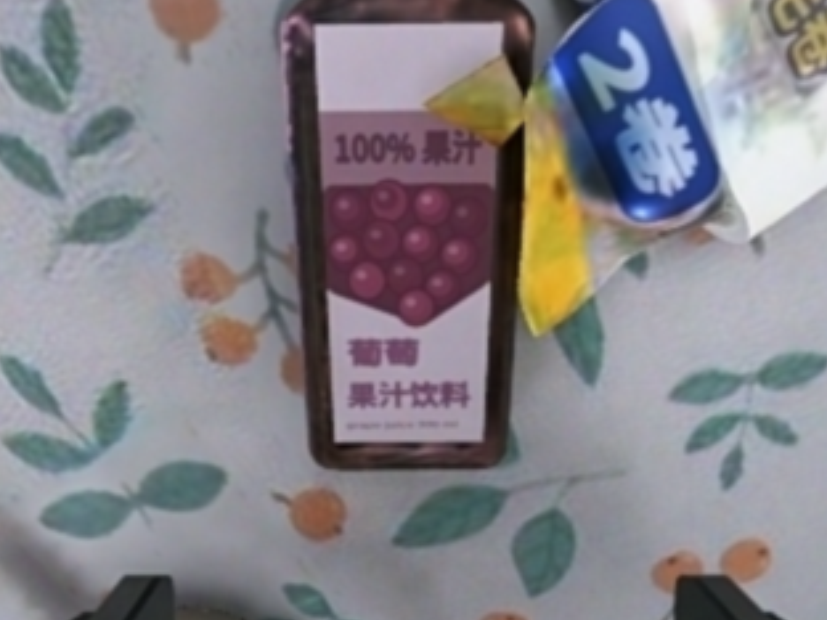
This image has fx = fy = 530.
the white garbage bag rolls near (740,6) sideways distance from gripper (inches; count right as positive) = 2.7
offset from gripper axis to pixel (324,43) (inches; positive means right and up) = (-0.8, 4.4)
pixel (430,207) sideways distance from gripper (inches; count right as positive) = 0.2
